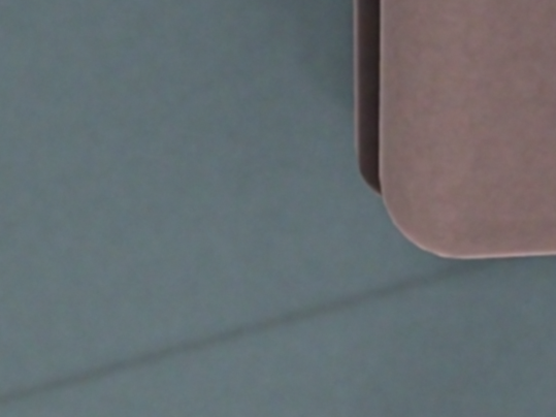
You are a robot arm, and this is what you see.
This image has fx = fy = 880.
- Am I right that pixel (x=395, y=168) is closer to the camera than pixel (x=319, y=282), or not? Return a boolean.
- true
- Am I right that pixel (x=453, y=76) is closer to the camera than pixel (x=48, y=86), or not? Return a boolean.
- true
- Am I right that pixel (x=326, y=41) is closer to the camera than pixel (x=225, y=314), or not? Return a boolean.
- true
